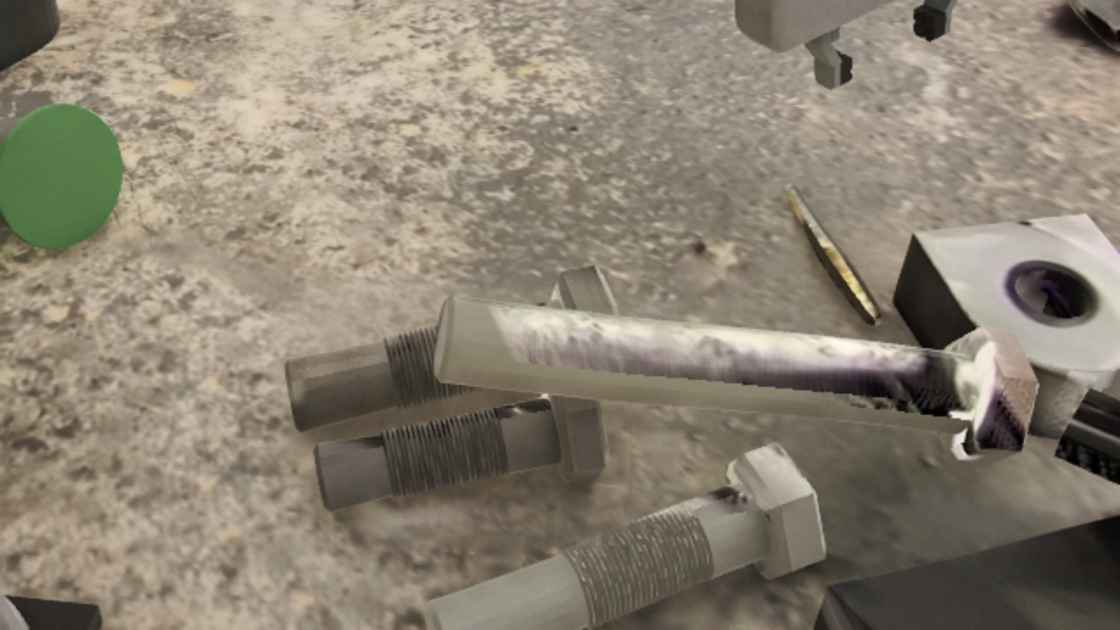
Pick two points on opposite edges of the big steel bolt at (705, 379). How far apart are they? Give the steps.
Physical span ~ 33.9 cm
Endpoints: (434, 363), (1035, 400)
Span in the image = sqrt((1035 - 434)**2 + (400 - 363)**2) = 602 px
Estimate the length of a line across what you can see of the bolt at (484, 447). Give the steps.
Physical span ~ 16.3 cm
Endpoints: (315, 467), (605, 433)
Span in the image = sqrt((605 - 315)**2 + (467 - 433)**2) = 292 px
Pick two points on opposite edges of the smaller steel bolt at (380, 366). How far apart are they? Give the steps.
Physical span ~ 4.1 cm
Endpoints: (375, 343), (390, 409)
Span in the image = sqrt((390 - 375)**2 + (409 - 343)**2) = 68 px
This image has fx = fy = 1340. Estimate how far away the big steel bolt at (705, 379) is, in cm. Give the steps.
Distance = focal length * physical span / span in the image = 1340 * 33.9 / 602 = 75.5 cm
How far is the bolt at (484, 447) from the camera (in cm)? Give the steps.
Distance = focal length * physical span / span in the image = 1340 * 16.3 / 292 = 74.8 cm
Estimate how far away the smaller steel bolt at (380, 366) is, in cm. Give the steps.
Distance = focal length * physical span / span in the image = 1340 * 4.1 / 68 = 80.8 cm
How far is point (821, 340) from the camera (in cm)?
76.1
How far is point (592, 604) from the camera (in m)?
0.684
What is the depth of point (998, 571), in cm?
68.8
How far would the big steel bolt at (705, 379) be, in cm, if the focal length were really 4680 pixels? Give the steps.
Distance = focal length * physical span / span in the image = 4680 * 33.9 / 602 = 263.5 cm
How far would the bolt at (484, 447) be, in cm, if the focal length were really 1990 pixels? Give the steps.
Distance = focal length * physical span / span in the image = 1990 * 16.3 / 292 = 111.1 cm
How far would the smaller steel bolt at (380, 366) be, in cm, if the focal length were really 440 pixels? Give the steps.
Distance = focal length * physical span / span in the image = 440 * 4.1 / 68 = 26.5 cm
